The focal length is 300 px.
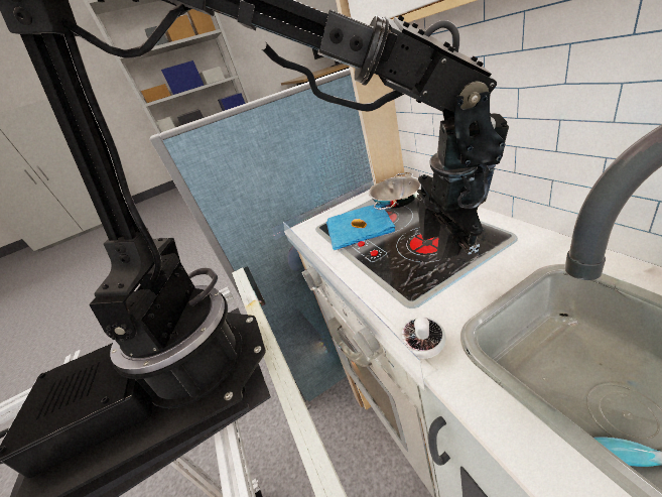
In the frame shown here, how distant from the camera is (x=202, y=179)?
0.573 meters

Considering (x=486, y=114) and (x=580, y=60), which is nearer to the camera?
(x=486, y=114)

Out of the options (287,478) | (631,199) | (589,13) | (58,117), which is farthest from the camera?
(287,478)

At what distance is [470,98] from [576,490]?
272mm

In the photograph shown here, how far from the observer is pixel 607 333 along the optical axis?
0.339m

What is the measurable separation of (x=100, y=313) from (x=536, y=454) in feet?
1.135

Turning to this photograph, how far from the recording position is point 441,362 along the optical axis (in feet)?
0.987

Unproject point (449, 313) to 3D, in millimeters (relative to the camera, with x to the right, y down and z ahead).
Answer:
(134, 72, 345)

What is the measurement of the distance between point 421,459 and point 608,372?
0.309 m

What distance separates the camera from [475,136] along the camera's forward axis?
22.6 centimetres

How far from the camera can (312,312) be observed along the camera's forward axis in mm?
842

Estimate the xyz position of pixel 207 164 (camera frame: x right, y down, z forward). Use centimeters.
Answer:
(-23.8, -16.1, 56.6)

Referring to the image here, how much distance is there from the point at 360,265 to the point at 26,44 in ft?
1.269

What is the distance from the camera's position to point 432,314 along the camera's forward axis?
35.0 centimetres

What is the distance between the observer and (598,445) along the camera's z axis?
217mm

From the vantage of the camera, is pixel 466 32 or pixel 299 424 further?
pixel 466 32

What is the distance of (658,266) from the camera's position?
32.3 cm

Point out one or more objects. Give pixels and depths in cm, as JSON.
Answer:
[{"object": "silver metal pan", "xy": [382, 192], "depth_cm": 60.0}, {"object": "blue cloth", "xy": [351, 234], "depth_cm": 51.2}, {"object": "toy oven door", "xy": [388, 402], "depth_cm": 53.3}]
